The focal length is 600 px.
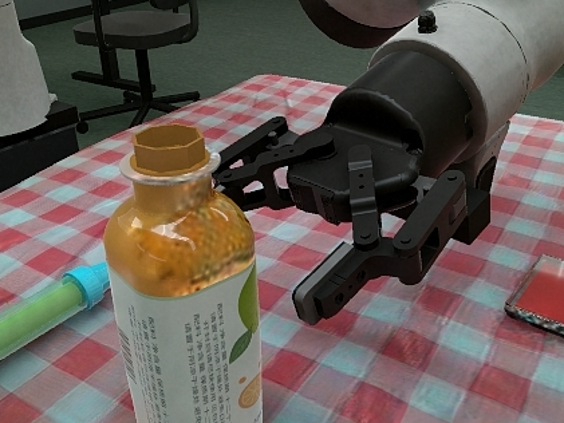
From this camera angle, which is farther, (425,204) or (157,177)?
(425,204)

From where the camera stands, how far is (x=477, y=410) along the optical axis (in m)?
0.36

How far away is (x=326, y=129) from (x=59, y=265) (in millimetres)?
267

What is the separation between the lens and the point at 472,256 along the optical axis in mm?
503

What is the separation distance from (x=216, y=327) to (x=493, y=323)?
0.24m

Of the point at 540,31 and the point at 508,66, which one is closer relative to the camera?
the point at 508,66

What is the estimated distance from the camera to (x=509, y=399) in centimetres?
36.3

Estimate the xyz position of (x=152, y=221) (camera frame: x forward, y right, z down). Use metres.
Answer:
(0.247, -0.053, 0.004)

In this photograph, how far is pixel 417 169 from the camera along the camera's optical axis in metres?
0.31

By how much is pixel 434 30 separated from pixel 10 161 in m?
0.57

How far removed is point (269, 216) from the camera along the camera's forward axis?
569 mm

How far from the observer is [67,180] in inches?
25.20

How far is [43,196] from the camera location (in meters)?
0.61

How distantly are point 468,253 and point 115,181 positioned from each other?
36.5 cm

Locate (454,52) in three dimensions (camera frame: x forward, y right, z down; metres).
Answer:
(0.335, 0.095, -0.088)

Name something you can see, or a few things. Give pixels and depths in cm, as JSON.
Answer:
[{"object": "red flat case", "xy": [553, 283], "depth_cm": 44.5}, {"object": "orange juice drink bottle", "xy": [178, 221], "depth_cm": 24.7}]

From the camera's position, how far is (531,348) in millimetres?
403

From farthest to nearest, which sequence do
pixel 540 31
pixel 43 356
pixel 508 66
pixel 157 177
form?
pixel 43 356
pixel 540 31
pixel 508 66
pixel 157 177
